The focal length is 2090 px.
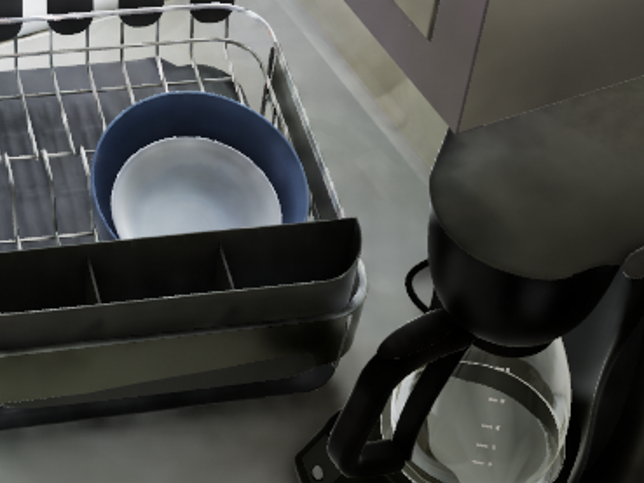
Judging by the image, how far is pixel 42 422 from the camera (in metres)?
1.519

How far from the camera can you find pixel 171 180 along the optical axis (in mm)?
1627

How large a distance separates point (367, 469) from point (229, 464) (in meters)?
0.132

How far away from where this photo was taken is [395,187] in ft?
5.848

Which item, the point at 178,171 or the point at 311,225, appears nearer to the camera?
the point at 311,225

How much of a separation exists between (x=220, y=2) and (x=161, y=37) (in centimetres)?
13.1

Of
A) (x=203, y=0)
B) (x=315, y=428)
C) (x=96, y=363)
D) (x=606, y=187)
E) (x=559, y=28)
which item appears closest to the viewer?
(x=559, y=28)

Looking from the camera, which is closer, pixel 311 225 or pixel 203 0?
pixel 311 225

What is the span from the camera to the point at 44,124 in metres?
1.750

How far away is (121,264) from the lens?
4.904 ft

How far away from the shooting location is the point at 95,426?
1.561 m

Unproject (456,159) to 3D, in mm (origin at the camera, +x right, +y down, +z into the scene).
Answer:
(87, -53, 1359)

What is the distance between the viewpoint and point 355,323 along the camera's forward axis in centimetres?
153.7

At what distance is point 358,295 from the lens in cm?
152.4

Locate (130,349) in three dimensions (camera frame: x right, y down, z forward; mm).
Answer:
(-135, 76, 1473)

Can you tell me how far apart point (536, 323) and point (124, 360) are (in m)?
0.309

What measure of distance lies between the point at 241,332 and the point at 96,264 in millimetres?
114

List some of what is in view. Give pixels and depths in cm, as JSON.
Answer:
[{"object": "dish rack", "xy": [163, 351], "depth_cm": 148.5}, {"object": "cutlery holder", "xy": [91, 290], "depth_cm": 147.5}, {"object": "glass coffee carafe", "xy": [456, 403], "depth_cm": 145.1}]
